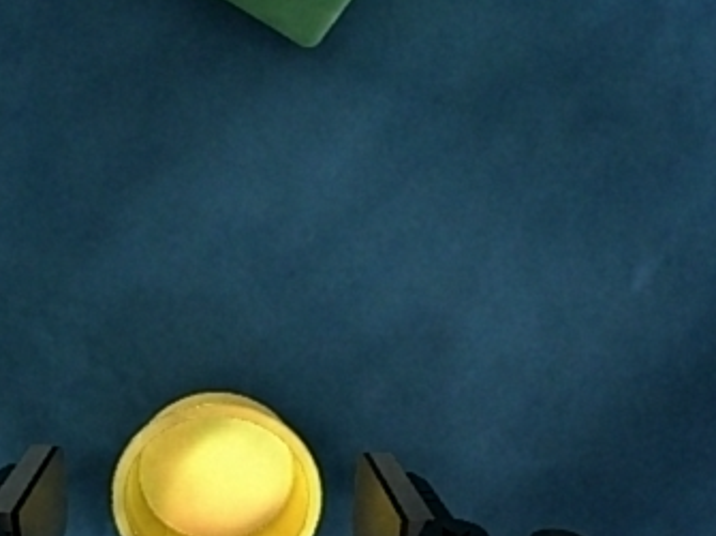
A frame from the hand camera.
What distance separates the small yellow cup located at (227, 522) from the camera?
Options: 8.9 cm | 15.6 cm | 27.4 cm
15.6 cm
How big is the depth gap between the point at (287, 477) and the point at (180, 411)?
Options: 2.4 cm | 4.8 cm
2.4 cm
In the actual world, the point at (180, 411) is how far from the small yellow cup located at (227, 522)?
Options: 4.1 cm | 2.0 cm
4.1 cm
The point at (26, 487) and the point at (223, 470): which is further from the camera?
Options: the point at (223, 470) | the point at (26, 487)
the point at (223, 470)
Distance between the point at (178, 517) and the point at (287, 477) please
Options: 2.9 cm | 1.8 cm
2.9 cm
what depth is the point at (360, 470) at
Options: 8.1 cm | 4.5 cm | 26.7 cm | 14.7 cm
14.7 cm
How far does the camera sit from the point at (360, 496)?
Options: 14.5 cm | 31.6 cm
14.5 cm
